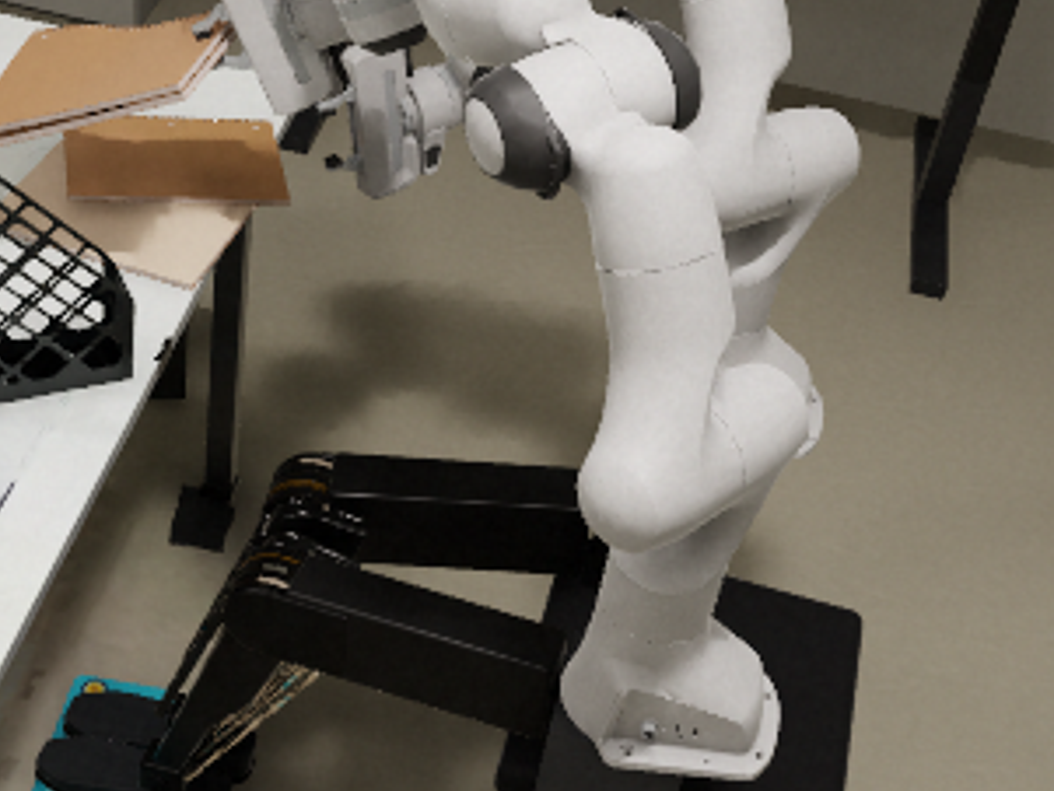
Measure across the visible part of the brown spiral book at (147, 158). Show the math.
Real size: about 26.0 cm
Opposite edges: (66, 157), (279, 162)
Size in the image = sqrt((279 - 66)^2 + (162 - 157)^2) = 213 px
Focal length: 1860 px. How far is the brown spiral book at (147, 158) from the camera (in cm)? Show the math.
Depth = focal length * real size / size in the image = 1860 * 26.0 / 213 = 227.0 cm
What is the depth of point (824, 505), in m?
3.172
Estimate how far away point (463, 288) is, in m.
3.471
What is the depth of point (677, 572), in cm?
170.3
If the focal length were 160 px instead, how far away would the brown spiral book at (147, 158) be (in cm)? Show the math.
Depth = focal length * real size / size in the image = 160 * 26.0 / 213 = 19.5 cm
